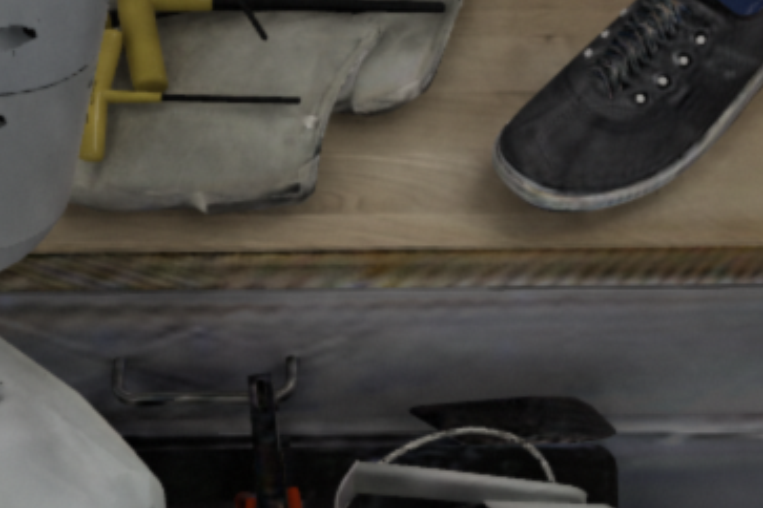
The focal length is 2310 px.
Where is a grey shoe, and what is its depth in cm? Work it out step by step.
Pixel: (652, 53)
Edge pixels: (620, 14), (731, 127)
Span in pixels = √((731 − 620)² + (127 − 14)²) = 158 px
True span ≈ 9.2 cm
Depth = focal length × true span ÷ span in pixels = 2310 × 9.2 ÷ 158 = 134.5 cm
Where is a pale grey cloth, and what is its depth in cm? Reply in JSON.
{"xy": [375, 80], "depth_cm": 130.8}
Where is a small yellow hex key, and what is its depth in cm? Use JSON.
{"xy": [104, 74], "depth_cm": 128.2}
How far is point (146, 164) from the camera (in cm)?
126.7
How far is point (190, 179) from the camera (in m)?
1.263
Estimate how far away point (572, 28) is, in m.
1.362
